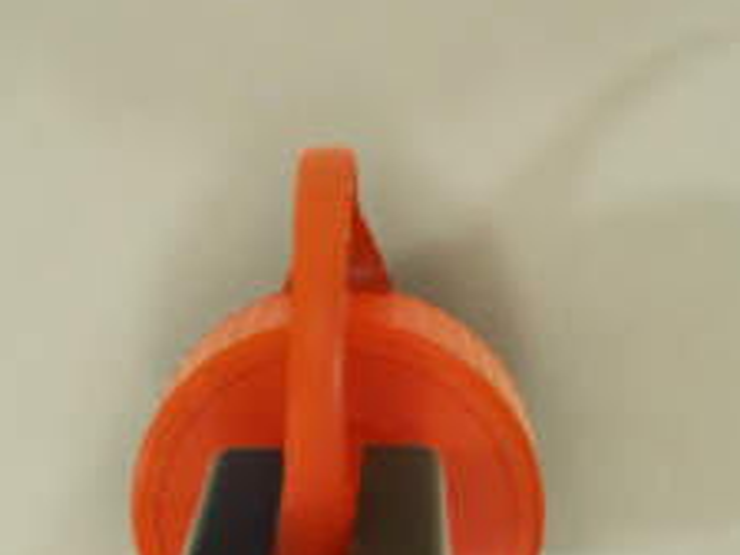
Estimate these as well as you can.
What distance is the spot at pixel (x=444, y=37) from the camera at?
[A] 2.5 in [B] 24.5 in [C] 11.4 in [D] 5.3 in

[D] 5.3 in

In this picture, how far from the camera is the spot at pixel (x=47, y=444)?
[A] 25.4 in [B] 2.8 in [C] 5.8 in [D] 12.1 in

[C] 5.8 in

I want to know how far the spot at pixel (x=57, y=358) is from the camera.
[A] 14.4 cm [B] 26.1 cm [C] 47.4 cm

[A] 14.4 cm

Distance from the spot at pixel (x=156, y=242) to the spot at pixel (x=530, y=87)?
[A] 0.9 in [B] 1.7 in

[B] 1.7 in

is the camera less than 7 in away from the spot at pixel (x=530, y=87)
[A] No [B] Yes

[B] Yes

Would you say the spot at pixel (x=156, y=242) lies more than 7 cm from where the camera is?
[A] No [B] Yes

[B] Yes

